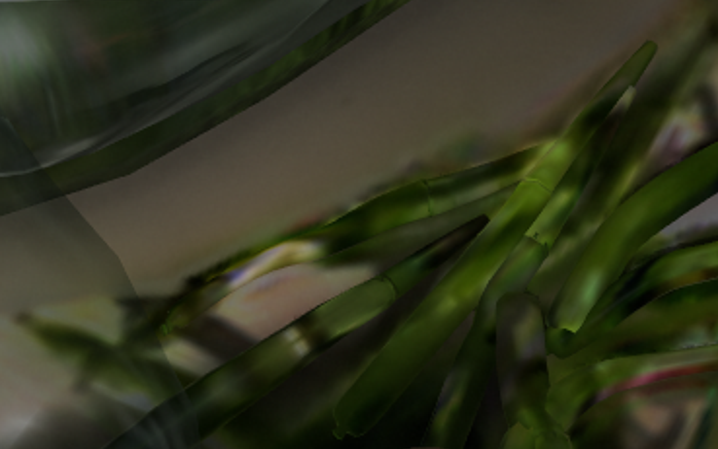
The camera is separated from the green pepper near [627, 236] by 1.28m.
The distance between the lens and the spot at pixel [602, 234] is 1.28m.
The distance between the camera and the spot at pixel [477, 397] comes out to 1.27m.
The vector from the green pepper near [627, 236] to the spot at pixel [392, 286] has a length of 0.07m.
